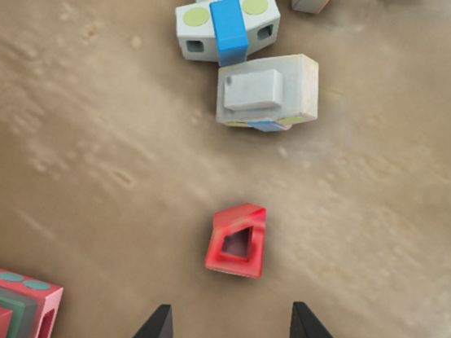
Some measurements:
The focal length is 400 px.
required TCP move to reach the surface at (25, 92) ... 3.3 inches to the left, then 1.7 inches up, then 3.0 inches forward
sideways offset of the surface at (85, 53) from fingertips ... 2.4 inches to the left
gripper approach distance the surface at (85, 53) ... 3.3 inches
